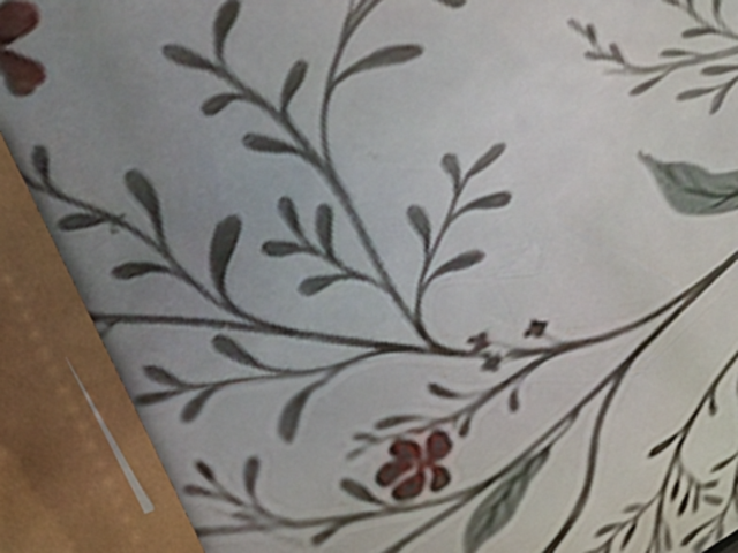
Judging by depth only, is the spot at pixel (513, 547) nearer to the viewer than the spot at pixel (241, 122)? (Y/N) N
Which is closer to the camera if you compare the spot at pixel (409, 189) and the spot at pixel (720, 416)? the spot at pixel (409, 189)
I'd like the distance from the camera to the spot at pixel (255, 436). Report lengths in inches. approx. 5.9 inches
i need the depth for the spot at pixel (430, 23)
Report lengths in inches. approx. 5.1 inches
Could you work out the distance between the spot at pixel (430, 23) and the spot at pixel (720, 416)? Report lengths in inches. approx. 4.1 inches
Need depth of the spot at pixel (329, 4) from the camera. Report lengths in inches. approx. 4.9 inches
